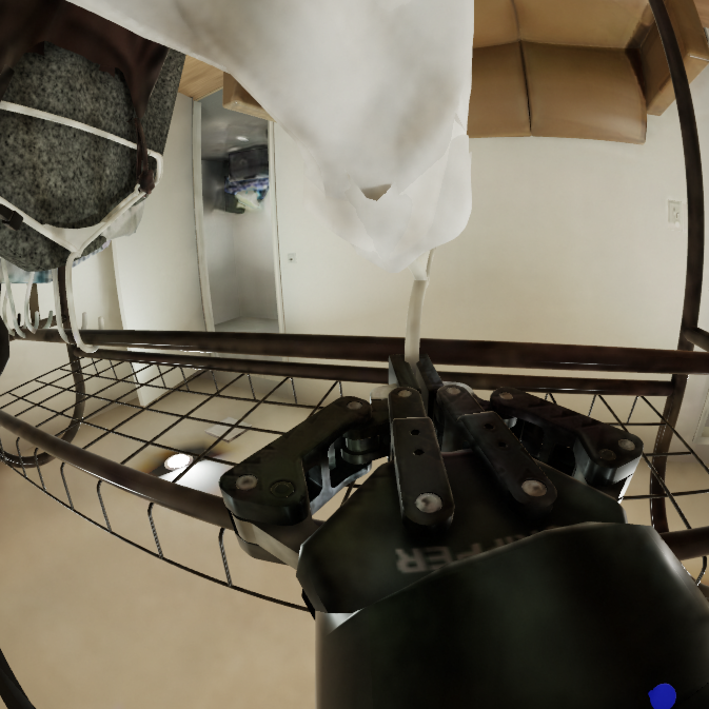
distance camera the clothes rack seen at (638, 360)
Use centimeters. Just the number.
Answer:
18.5
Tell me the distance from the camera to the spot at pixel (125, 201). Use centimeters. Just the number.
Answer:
35.3
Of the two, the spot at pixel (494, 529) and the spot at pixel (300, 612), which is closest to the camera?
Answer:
spot at pixel (494, 529)
